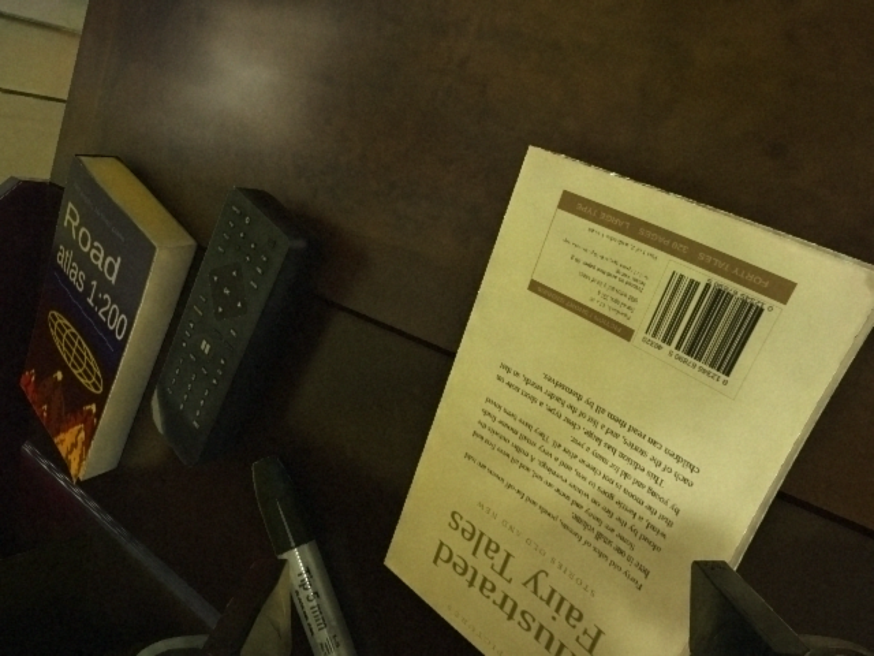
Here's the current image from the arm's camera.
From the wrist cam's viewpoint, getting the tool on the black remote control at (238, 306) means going up.
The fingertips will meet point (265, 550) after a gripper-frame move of 4.4 inches left, 3.8 inches down and 9.3 inches forward.
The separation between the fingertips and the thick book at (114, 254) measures 13.7 inches.
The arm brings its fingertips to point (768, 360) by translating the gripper 3.5 inches right, 1.7 inches up and 2.0 inches forward.
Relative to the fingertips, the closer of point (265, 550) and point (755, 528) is point (755, 528).
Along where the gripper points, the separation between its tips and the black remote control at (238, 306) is 8.1 inches.
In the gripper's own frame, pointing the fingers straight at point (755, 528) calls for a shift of 3.9 inches right and 0.8 inches down.
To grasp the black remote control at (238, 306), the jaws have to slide left.
